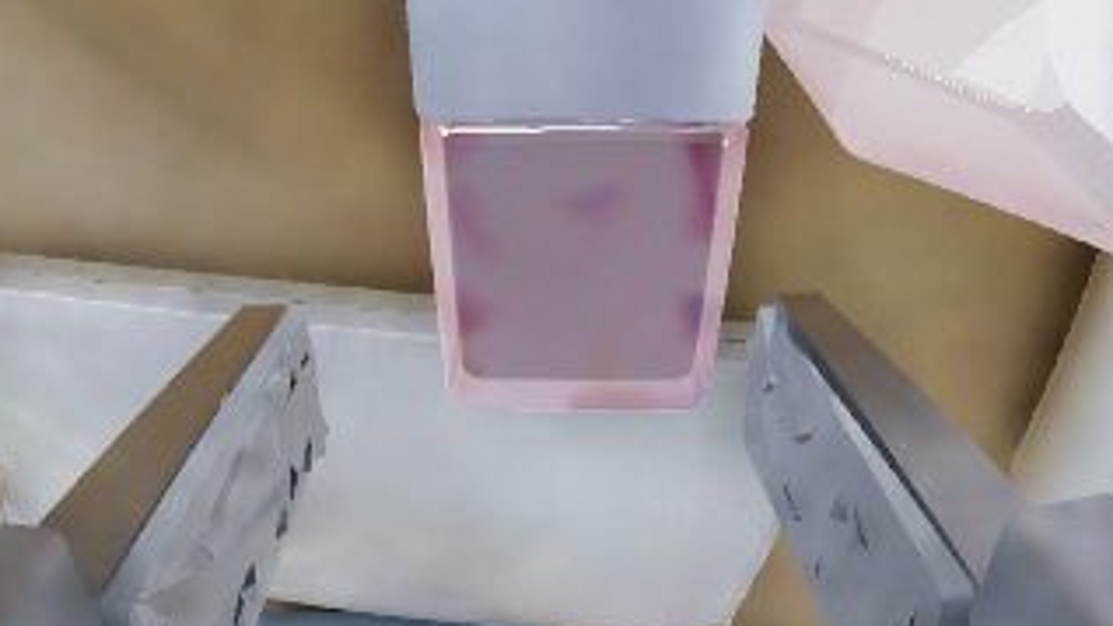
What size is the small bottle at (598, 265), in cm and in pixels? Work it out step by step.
True span: about 2.7 cm
Edge pixels: (434, 265), (728, 265)
Span in pixels = 728 - 434 = 294 px
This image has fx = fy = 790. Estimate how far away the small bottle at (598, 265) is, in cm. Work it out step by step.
Depth = focal length * true span / span in pixels = 790 * 2.7 / 294 = 7.3 cm
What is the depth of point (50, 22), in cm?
8.2
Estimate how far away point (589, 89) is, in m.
0.061
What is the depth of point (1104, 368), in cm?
8.6
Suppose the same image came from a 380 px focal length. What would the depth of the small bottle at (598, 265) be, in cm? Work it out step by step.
Depth = focal length * true span / span in pixels = 380 * 2.7 / 294 = 3.5 cm
